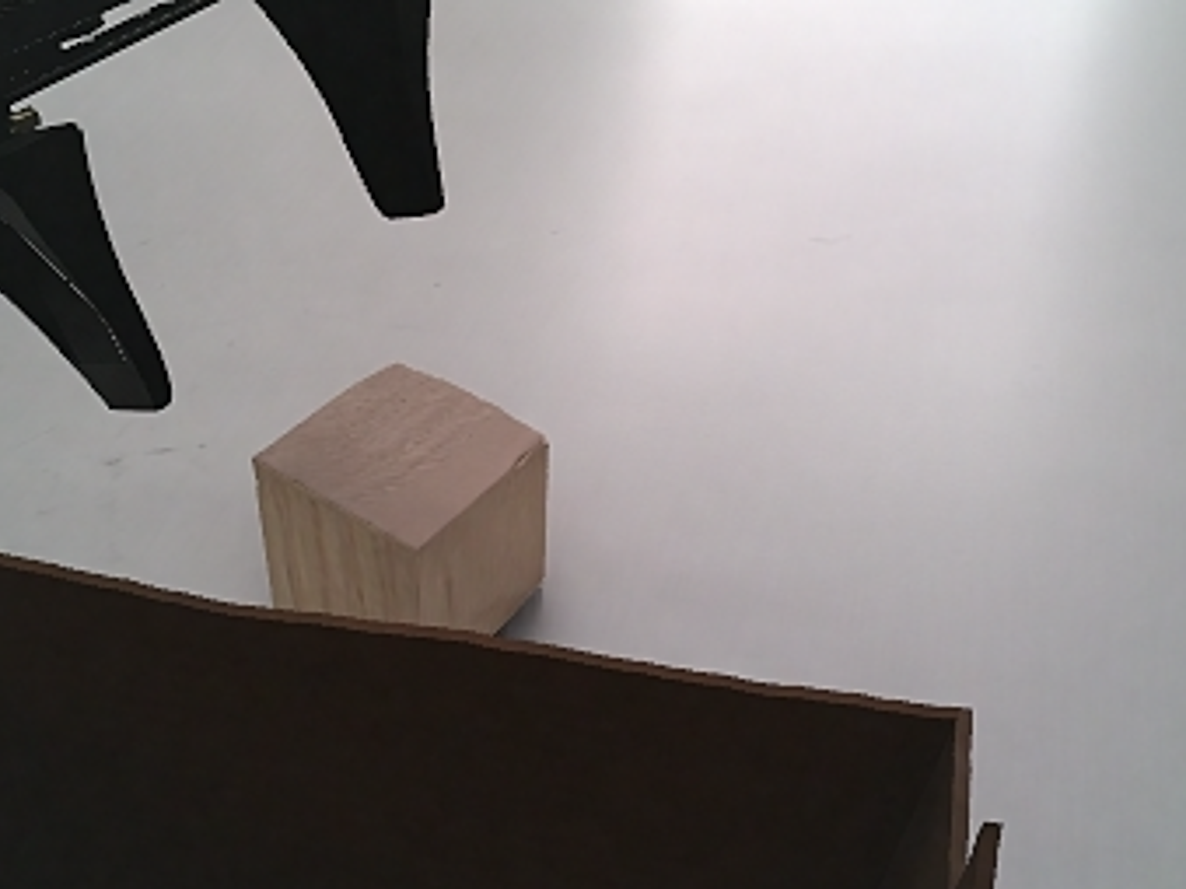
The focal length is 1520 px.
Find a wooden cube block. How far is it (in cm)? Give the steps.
Position in the image: (467, 474)
Opposite edges: (255, 474), (545, 511)
Size in pixels = sqrt((545 - 255)^2 + (511 - 474)^2) = 292 px
Physical size ≈ 8.1 cm
Depth = focal length * physical size / size in pixels = 1520 * 8.1 / 292 = 42.2 cm
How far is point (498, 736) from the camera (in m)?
0.167
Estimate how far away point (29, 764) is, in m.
0.181
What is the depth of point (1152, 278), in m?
0.597
